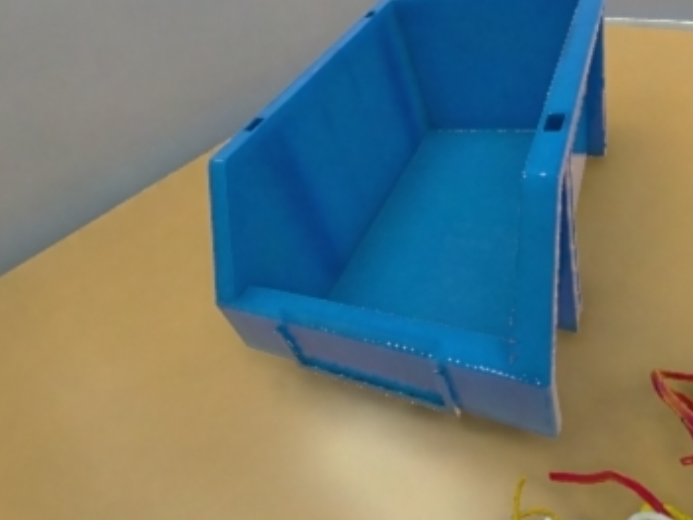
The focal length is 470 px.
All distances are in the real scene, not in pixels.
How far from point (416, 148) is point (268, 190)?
16.8 cm

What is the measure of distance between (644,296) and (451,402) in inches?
4.55

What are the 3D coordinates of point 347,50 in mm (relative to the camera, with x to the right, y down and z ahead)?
(3, -133, 271)

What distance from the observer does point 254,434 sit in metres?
0.252

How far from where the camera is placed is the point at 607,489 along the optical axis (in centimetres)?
18.3

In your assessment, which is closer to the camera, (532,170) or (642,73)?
(532,170)

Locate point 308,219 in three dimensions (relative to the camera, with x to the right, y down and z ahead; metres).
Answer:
(-0.018, -0.028, 0.263)

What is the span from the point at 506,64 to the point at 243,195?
8.21 inches

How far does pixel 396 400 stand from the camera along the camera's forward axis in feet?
0.775

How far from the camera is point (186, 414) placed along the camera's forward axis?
0.902ft

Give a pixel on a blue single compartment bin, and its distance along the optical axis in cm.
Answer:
(428, 262), 28.0 cm

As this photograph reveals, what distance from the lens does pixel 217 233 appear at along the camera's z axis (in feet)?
0.734

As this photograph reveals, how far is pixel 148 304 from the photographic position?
0.350 metres

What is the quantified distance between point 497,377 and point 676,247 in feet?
0.482

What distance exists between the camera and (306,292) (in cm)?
27.1

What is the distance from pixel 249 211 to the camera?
227 mm
